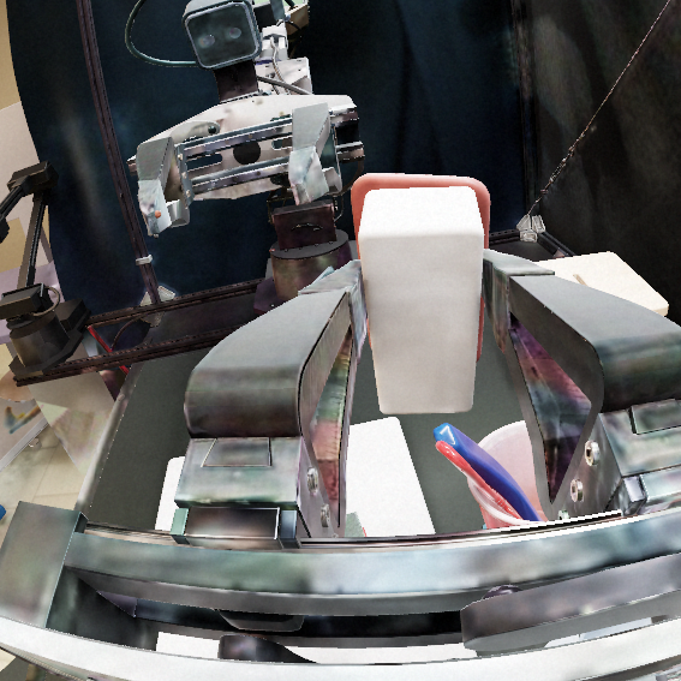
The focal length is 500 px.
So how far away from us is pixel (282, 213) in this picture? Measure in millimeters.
710 mm
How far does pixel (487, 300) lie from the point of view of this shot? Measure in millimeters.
132 mm
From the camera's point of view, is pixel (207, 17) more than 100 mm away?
Yes
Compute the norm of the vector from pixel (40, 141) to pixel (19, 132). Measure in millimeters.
732 mm
